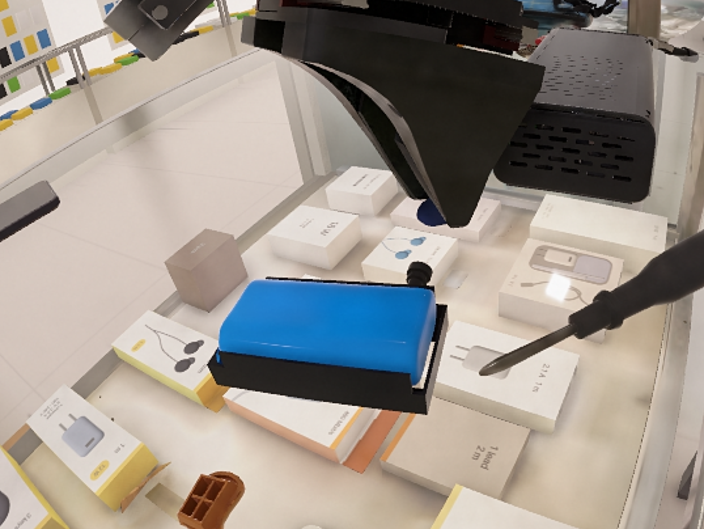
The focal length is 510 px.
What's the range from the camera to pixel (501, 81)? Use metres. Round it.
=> 0.18 meters.
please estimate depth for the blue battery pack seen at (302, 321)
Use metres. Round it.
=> 0.16 meters.
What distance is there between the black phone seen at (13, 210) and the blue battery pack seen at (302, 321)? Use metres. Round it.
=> 0.33 meters.
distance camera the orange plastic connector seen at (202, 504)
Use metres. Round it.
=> 0.13 meters.
